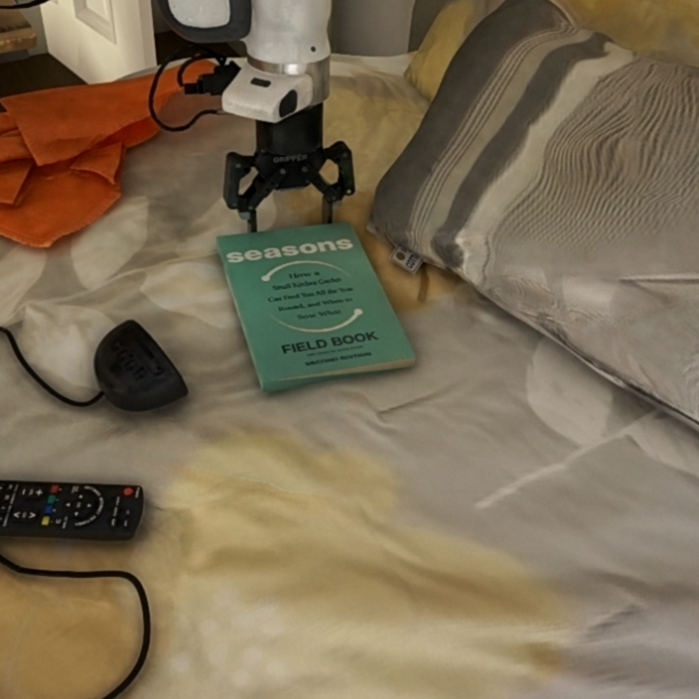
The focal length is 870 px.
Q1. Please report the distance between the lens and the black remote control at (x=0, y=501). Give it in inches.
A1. 29

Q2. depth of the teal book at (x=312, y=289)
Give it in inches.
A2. 37

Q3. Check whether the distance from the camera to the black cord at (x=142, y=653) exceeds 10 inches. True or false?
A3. true

